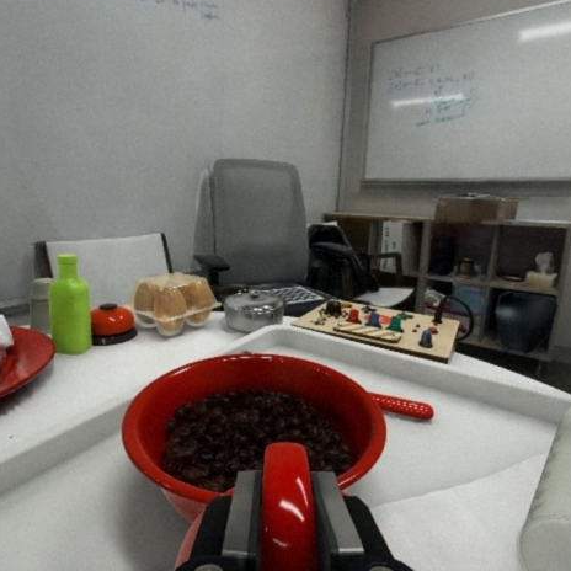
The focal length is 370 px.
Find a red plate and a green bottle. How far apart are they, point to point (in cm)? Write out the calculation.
Red plate: pixel (22, 363), depth ≈ 39.3 cm
Green bottle: pixel (63, 293), depth ≈ 43.7 cm
Gap in the image plane ≈ 7.4 cm
Depth gap = 43.7 − 39.3 = 4.4 cm
Total distance = √(gap in the image plane² + depth gap²) = √(7.4² + 4.4²) = 8.6 cm
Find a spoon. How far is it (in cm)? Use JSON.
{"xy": [388, 403], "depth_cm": 33.5}
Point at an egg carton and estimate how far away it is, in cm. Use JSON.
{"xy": [156, 299], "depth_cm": 50.2}
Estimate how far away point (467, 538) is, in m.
0.20
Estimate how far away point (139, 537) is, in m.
0.21
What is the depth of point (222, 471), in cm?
22.8
